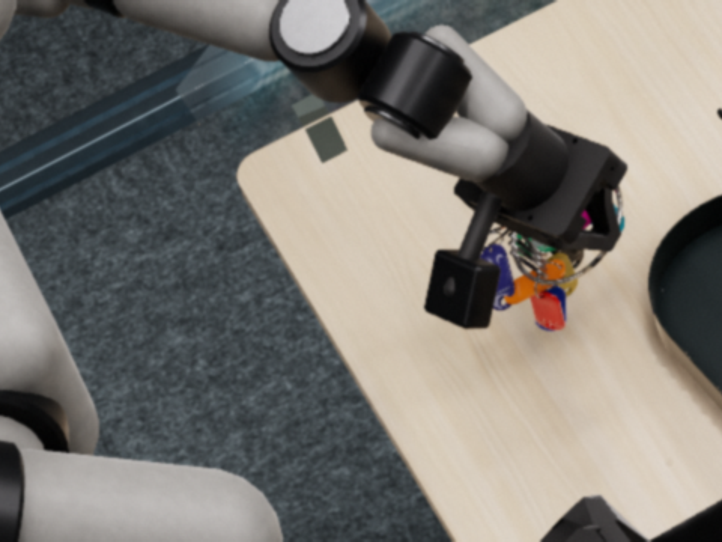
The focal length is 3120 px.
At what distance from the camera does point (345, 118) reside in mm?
2317

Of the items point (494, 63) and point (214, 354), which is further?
point (214, 354)

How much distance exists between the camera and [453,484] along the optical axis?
2.105 m

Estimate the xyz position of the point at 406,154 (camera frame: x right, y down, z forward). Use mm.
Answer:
(28, -72, 1927)

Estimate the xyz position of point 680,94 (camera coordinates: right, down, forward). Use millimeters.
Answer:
(232, -128, 2268)

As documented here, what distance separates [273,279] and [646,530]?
1.130 meters

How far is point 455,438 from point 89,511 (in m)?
0.570

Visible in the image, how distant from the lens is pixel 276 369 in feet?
10.070

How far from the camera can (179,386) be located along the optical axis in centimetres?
308.0

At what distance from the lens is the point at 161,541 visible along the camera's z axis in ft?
5.259

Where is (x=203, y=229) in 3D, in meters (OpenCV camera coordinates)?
(-0.161, -0.042, 3.193)

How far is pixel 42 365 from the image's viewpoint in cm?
163.0

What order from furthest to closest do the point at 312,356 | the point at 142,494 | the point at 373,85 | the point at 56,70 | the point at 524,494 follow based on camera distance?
1. the point at 56,70
2. the point at 312,356
3. the point at 524,494
4. the point at 373,85
5. the point at 142,494

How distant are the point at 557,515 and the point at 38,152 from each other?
1.293 meters

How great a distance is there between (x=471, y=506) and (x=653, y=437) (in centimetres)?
13.1

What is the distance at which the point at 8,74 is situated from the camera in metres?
3.375

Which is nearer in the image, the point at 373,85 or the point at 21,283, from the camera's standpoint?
the point at 21,283

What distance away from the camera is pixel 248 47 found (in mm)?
1944

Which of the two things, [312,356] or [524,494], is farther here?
[312,356]

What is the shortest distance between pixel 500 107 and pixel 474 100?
0.054 feet

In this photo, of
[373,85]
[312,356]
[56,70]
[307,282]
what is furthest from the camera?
[56,70]

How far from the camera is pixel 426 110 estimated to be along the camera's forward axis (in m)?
1.908

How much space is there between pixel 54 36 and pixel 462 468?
4.595 ft
